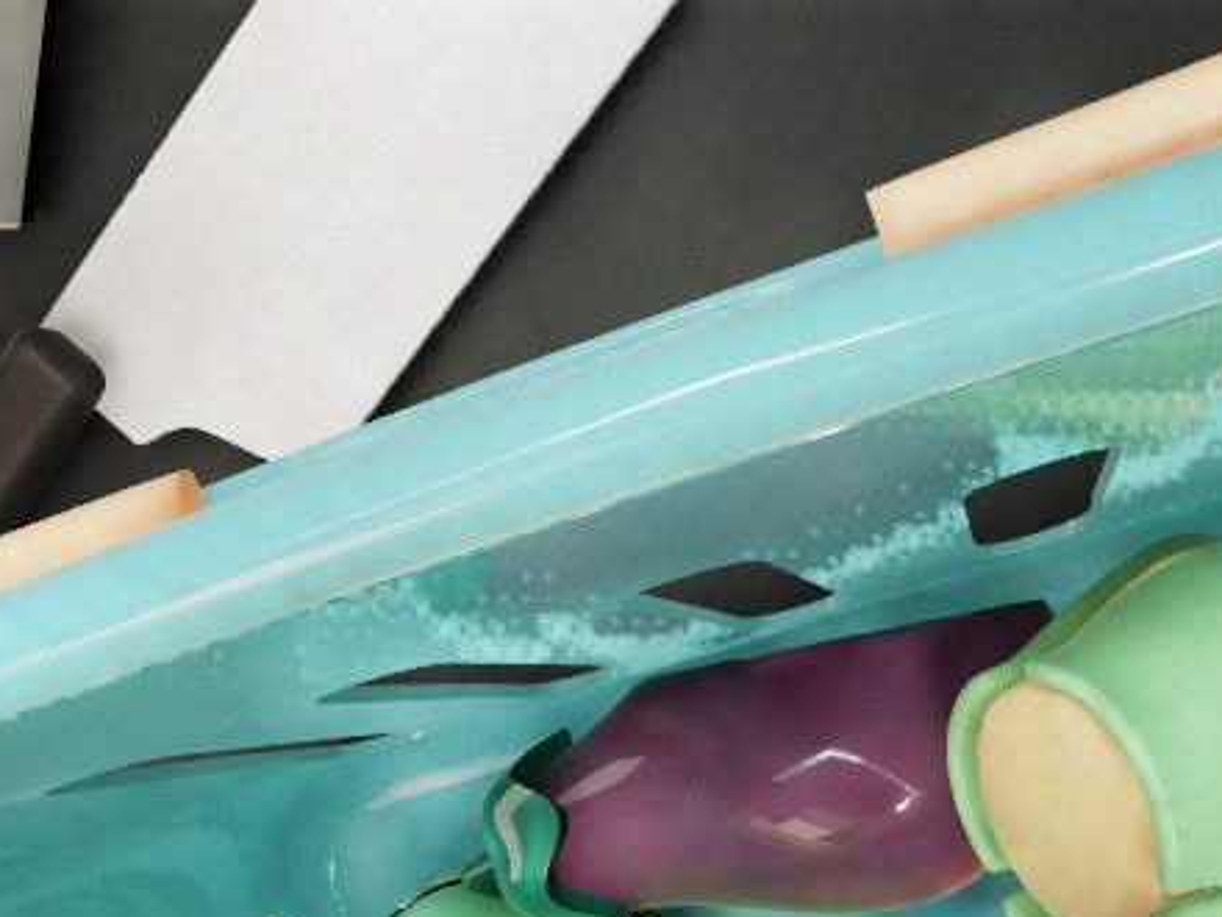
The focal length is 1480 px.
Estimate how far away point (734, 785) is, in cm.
17.1
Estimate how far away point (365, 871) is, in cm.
22.6
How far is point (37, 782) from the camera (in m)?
0.134
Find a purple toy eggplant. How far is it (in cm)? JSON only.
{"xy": [667, 801], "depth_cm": 17.7}
